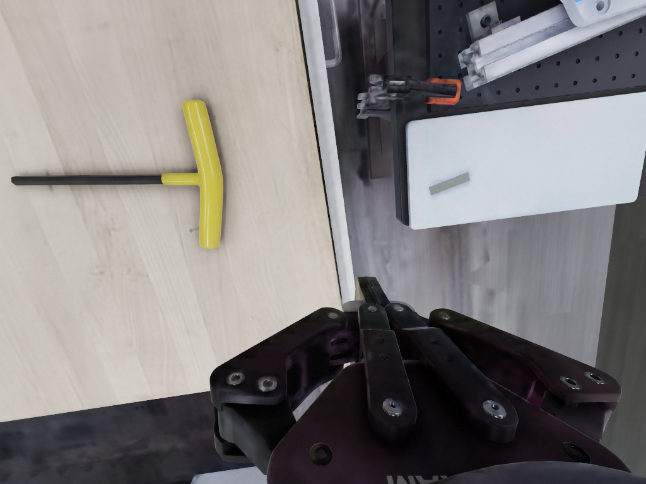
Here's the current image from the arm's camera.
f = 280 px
Input: For alignment with the yellow wrench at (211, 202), how much vertical motion in the tool frame does the gripper need (cm)?
Output: up by 4.0 cm
Input: For alignment with the white rectangular panel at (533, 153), how much vertical motion in the tool frame does the gripper need (cm)?
Output: up by 8.6 cm
Input: For alignment with the surface at (212, 239), how much vertical motion in the tool frame does the gripper need (cm)?
Output: up by 0.6 cm
